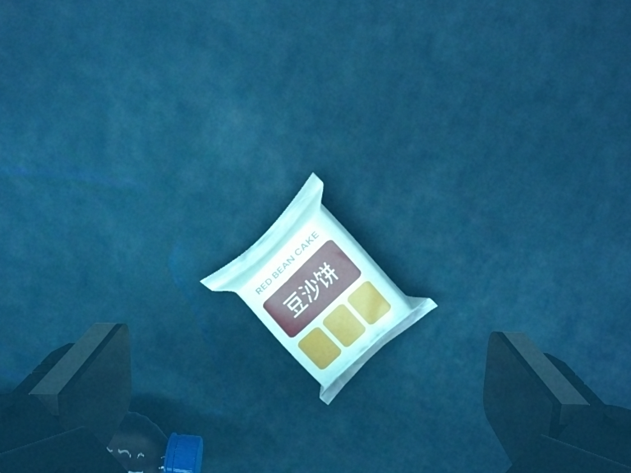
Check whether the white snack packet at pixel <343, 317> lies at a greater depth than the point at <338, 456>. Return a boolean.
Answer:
False
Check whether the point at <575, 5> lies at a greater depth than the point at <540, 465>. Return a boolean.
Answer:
True
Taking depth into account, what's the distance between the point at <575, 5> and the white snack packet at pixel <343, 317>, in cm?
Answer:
22.2 centimetres.
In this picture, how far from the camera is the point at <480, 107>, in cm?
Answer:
35.5 centimetres.
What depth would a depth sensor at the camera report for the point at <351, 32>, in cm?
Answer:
34.4 centimetres.
